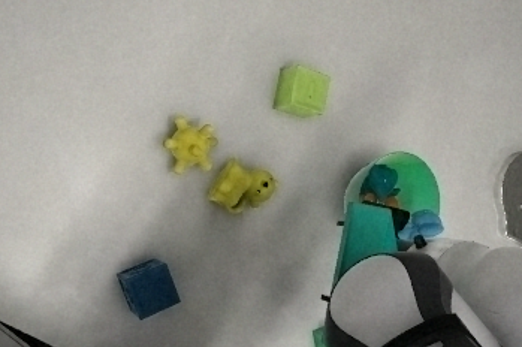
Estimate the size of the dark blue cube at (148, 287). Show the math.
Physical size ≈ 6.3 cm
Opposite edges: (125, 297), (171, 279)
Size in pixels = √((171 − 125)² + (297 − 279)²) = 49 px
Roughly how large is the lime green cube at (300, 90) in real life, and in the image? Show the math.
Physical size ≈ 7.5 cm
Opposite edges: (276, 86), (327, 96)
Size in pixels = √((327 − 276)² + (96 − 86)²) = 52 px
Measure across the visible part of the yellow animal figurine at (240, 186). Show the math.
Physical size ≈ 7.1 cm
Opposite edges: (220, 174), (264, 201)
Size in pixels = √((264 − 220)² + (201 − 174)²) = 52 px
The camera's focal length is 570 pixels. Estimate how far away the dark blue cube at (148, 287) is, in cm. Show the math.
Depth = focal length × physical size ÷ size in pixels = 570 × 6.3 ÷ 49 = 73.3 cm
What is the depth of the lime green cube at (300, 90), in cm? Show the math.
Depth = focal length × physical size ÷ size in pixels = 570 × 7.5 ÷ 52 = 82.2 cm
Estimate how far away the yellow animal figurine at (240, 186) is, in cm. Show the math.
Depth = focal length × physical size ÷ size in pixels = 570 × 7.1 ÷ 52 = 77.8 cm
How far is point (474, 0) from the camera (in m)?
0.975
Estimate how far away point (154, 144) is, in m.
0.743
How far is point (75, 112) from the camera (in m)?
0.697
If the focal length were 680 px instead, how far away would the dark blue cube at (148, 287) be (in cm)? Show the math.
Depth = focal length × physical size ÷ size in pixels = 680 × 6.3 ÷ 49 = 87.4 cm
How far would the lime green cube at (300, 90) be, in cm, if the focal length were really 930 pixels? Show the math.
Depth = focal length × physical size ÷ size in pixels = 930 × 7.5 ÷ 52 = 134.1 cm
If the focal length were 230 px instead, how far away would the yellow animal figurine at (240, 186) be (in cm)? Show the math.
Depth = focal length × physical size ÷ size in pixels = 230 × 7.1 ÷ 52 = 31.4 cm
